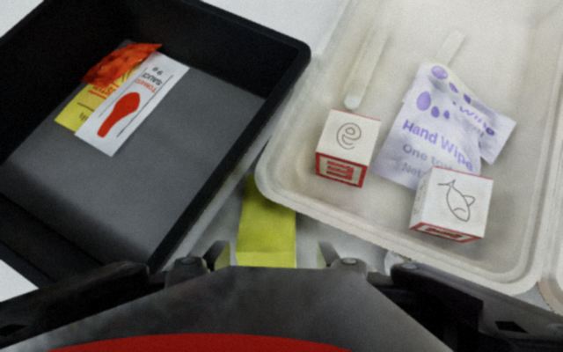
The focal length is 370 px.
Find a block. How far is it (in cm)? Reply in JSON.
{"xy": [349, 165], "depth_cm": 19.9}
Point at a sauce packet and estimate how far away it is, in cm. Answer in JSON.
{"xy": [144, 99], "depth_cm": 25.4}
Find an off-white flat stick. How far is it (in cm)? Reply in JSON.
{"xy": [443, 55], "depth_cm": 25.3}
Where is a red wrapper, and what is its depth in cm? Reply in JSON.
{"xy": [104, 76], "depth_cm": 26.2}
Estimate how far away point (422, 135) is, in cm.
21.8
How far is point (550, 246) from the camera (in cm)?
16.8
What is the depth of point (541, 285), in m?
0.162
